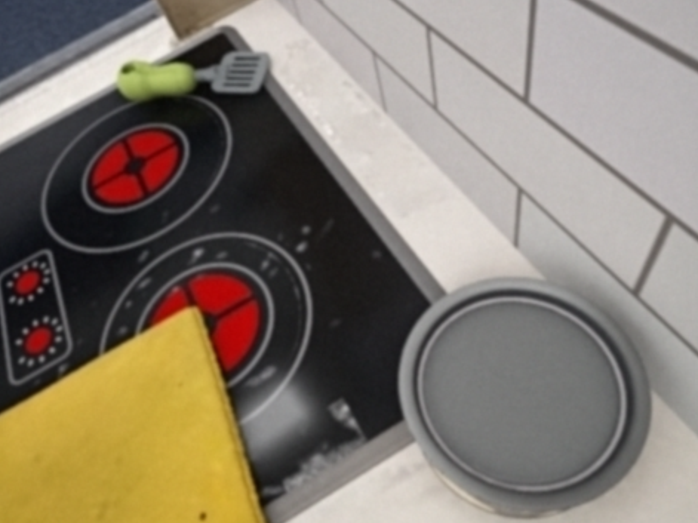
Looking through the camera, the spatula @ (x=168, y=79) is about 30 centimetres away.
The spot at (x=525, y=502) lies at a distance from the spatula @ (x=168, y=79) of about 27 centimetres.
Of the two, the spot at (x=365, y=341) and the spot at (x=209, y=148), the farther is the spot at (x=209, y=148).
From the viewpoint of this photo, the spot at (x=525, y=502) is 14 centimetres away.
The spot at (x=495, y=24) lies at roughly 15 centimetres from the camera.
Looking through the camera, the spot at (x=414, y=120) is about 24 centimetres away.
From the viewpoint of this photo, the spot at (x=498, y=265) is 21 centimetres away.
